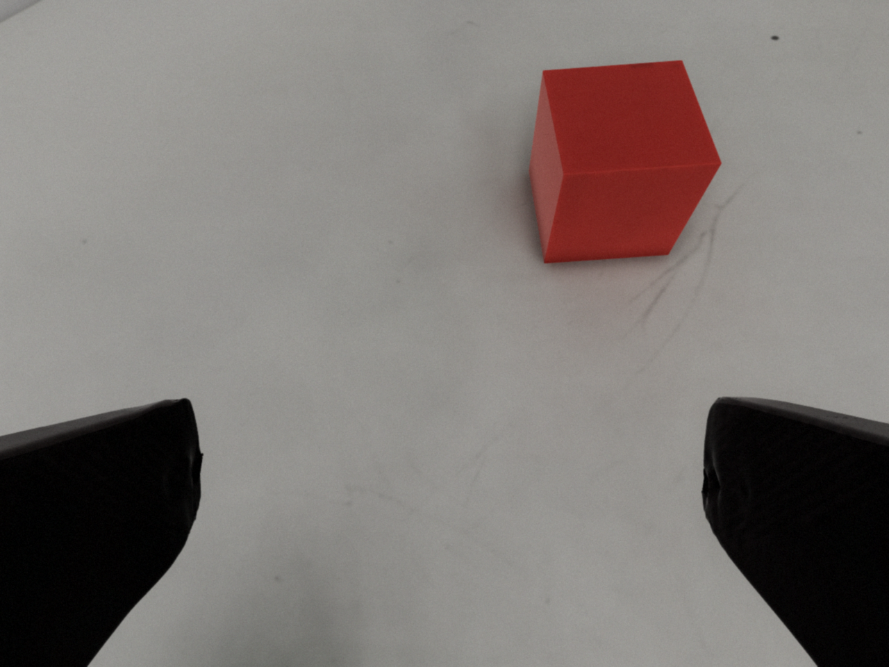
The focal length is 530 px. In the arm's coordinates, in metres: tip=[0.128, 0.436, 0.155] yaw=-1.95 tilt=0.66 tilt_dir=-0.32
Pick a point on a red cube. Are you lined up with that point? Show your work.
Red cube: pixel (641, 151)
Going straight down, the gripper lands at: (459, 525)
Gap right in the image ≈ 0.060 m
Gap up in the image ≈ 0.108 m
Image right, in the arm's axes = (cos(yaw), sin(yaw)) = (cos(-1.95), sin(-1.95)) = (-0.370, -0.929)
Image up, in the arm's axes = (-sin(yaw), cos(yaw)) = (0.929, -0.370)
Move = gap right · image right + gap up · image up = 0.060 · (-0.370, -0.929) + 0.108 · (0.929, -0.370) = (0.078, -0.096) m
New position = tip + move = (0.128, 0.436) + (0.078, -0.096) = (0.206, 0.340) m
Distance to move = √(0.078² + (-0.096)²) = 0.124 m
Lined up (within 0.02 m)? 0.124 ≥ 0.02, so no
